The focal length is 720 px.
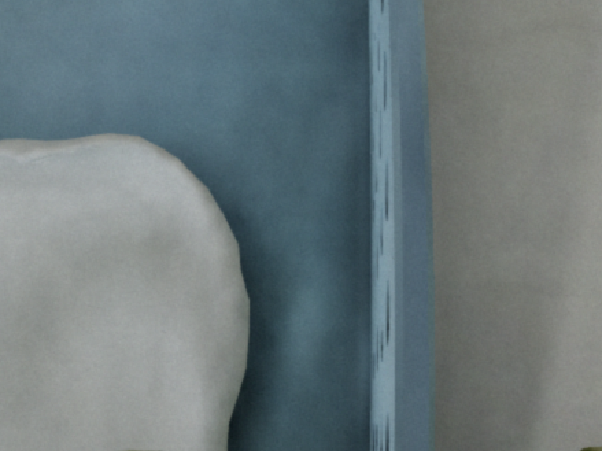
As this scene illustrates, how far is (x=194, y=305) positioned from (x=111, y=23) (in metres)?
0.092

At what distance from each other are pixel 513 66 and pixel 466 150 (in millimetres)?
26

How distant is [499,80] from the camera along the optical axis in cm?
16.8

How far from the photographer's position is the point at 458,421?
0.146 m

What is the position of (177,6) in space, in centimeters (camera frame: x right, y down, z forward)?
(-3.2, -5.8, 18.3)

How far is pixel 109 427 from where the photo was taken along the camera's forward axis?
13.5 cm

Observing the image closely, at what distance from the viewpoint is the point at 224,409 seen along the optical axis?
12.7cm

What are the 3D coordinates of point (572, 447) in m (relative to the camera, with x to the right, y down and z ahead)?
(0.058, 0.046, 0.141)

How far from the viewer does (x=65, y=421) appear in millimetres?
132

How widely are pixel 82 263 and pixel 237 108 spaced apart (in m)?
0.055

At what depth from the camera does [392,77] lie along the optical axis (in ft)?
0.250

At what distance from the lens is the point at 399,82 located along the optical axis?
2.96 inches

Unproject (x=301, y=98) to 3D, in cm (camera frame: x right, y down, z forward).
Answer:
(0.0, -3.0, 16.9)

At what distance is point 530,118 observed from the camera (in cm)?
16.4

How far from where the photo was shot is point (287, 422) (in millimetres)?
147
